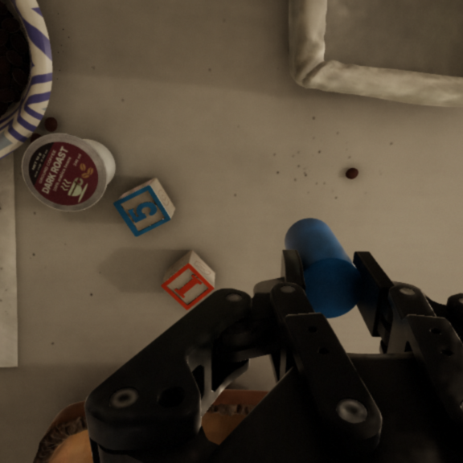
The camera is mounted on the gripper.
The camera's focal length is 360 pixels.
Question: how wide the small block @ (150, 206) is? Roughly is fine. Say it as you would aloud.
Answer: four centimetres

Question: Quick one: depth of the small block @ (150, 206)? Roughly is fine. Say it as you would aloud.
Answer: twenty-six centimetres

